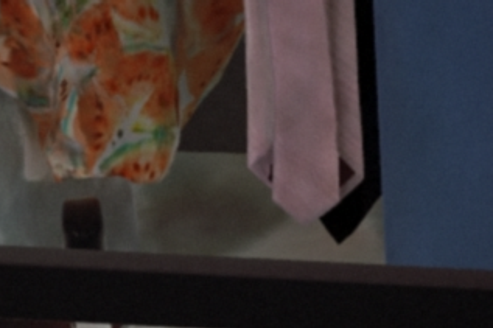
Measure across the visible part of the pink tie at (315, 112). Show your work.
Physical size: about 7.2 cm
Edge pixels: (247, 114), (359, 111)
Size in the image = sqrt((359 - 247)^2 + (114 - 111)^2) = 112 px
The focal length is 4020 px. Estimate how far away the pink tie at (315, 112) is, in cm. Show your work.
Depth = focal length * physical size / size in the image = 4020 * 7.2 / 112 = 258.4 cm
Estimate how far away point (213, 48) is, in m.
3.023
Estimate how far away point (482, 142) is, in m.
2.320
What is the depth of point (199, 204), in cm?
300.0
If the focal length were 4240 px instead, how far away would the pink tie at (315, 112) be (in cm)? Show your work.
Depth = focal length * physical size / size in the image = 4240 * 7.2 / 112 = 272.6 cm
